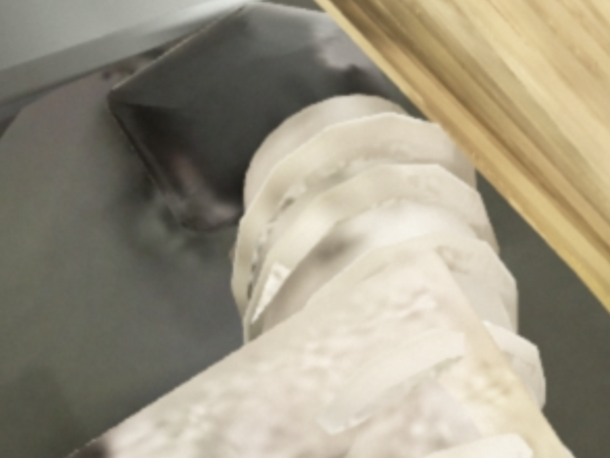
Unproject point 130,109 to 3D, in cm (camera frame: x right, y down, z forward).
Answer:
(-2.6, -1.8, 24.3)

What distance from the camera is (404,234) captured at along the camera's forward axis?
0.602 ft

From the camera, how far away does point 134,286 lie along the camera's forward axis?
23.1 cm

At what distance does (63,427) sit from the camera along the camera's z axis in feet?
0.713

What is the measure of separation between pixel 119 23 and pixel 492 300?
22.0cm

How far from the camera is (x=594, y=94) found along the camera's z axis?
0.188 m

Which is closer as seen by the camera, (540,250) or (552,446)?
(552,446)

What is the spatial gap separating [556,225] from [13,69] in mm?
124

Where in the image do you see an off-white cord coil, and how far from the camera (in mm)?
[375,261], 177 mm

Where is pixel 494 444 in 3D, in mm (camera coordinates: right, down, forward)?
(19, 22, 159)

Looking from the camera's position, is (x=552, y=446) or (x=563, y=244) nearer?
(x=552, y=446)

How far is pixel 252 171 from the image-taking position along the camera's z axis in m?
0.209

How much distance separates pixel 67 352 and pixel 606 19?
3.58 inches

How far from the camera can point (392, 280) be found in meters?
0.176

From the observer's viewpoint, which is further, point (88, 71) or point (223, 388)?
point (88, 71)

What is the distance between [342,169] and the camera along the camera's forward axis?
194 mm

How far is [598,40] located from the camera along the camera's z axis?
0.656ft

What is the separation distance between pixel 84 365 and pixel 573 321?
0.231ft
